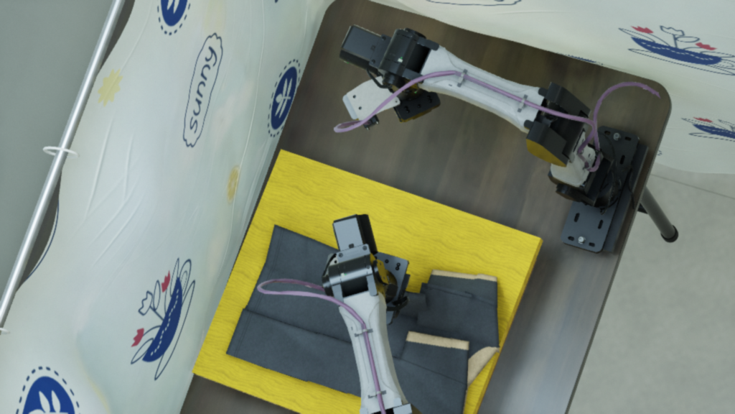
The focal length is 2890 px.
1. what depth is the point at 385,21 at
approximately 4.79 m
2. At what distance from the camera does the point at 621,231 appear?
approximately 4.61 m
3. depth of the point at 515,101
approximately 4.17 m
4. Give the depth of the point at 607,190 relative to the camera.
approximately 4.53 m
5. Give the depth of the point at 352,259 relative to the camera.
approximately 4.25 m
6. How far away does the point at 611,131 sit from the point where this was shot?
approximately 4.61 m
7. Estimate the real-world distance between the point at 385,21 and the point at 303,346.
approximately 0.58 m
